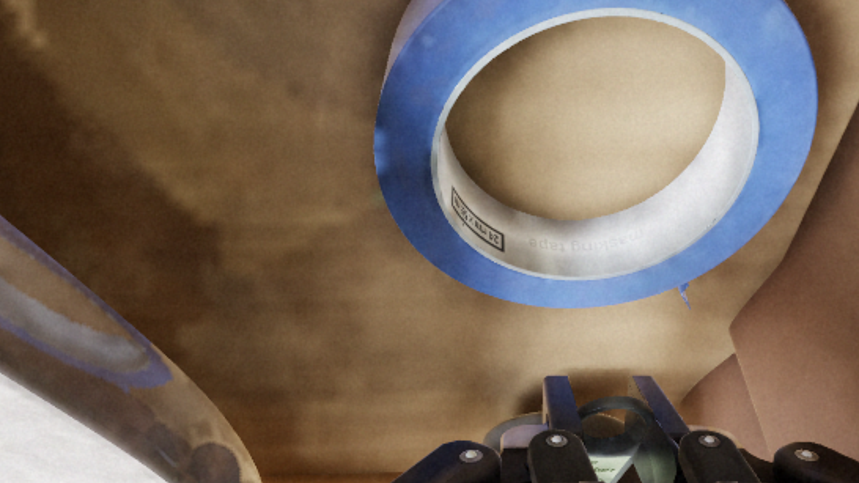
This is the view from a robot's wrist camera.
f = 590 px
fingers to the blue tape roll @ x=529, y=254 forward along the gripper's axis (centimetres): 2
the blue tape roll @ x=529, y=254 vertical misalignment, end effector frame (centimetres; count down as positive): -4
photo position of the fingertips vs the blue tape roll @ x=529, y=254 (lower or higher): lower
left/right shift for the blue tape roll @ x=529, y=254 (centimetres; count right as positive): -2
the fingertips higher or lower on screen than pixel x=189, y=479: higher
